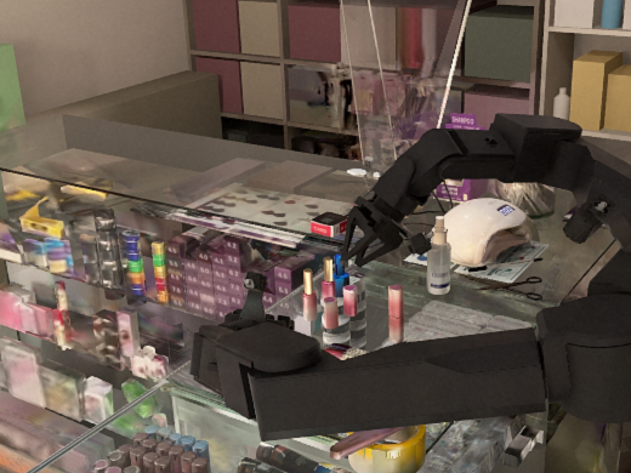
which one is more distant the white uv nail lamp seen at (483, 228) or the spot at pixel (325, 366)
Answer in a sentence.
The white uv nail lamp seen at (483, 228), it's more distant.
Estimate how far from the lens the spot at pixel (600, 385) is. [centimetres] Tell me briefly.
Roughly 95 centimetres.
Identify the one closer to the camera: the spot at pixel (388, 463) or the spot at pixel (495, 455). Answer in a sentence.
The spot at pixel (388, 463) is closest.
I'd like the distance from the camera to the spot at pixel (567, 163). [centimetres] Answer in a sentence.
I'd estimate 155 centimetres.
